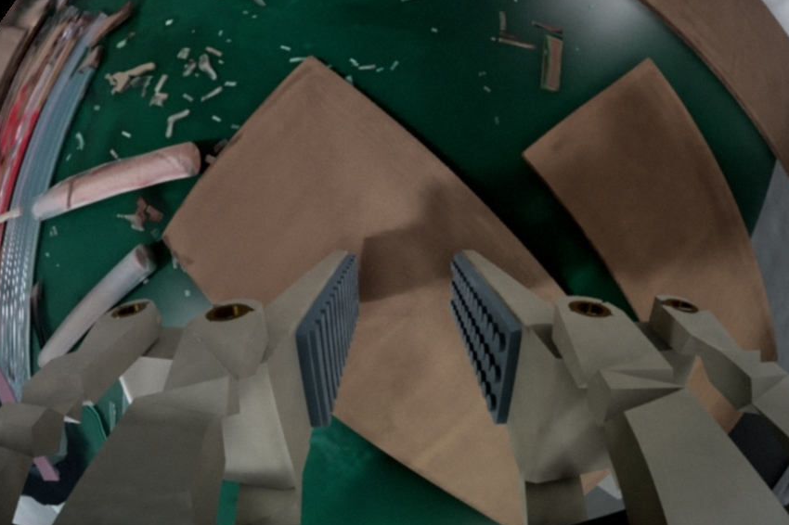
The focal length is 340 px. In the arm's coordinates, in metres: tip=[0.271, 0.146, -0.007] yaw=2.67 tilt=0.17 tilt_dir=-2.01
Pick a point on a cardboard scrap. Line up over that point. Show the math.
Cardboard scrap: at (549, 79)
Spot straight below the gripper: (403, 280)
Gap right in the image ≈ 0.058 m
Gap up in the image ≈ 0.079 m
Image right, in the arm's axes = (cos(yaw), sin(yaw)) = (cos(2.67), sin(2.67)) = (-0.891, 0.454)
Image up, in the arm's axes = (-sin(yaw), cos(yaw)) = (-0.454, -0.891)
Move = gap right × image right + gap up × image up = 0.058 × (-0.891, 0.454) + 0.079 × (-0.454, -0.891) = (-0.088, -0.044) m
New position = tip + move = (0.271, 0.146) + (-0.088, -0.044) = (0.183, 0.102) m
Length of the move = √((-0.088)² + (-0.044)²) = 0.098 m
Lined up before the move (within 0.02 m)? 0.098 ≥ 0.02, so no
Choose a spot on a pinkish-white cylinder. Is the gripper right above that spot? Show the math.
Pinkish-white cylinder: at (142, 165)
Spot straight below the gripper: (403, 280)
Gap right in the image ≈ -0.103 m
Gap up in the image ≈ 0.047 m
Image right, in the arm's axes = (cos(yaw), sin(yaw)) = (cos(2.67), sin(2.67)) = (-0.891, 0.454)
Image up, in the arm's axes = (-sin(yaw), cos(yaw)) = (-0.454, -0.891)
Move = gap right × image right + gap up × image up = -0.103 × (-0.891, 0.454) + 0.047 × (-0.454, -0.891) = (0.070, -0.089) m
New position = tip + move = (0.271, 0.146) + (0.070, -0.089) = (0.341, 0.057) m
Length of the move = √(0.070² + (-0.089)²) = 0.113 m
Lined up (within 0.02 m)? 0.113 ≥ 0.02, so no
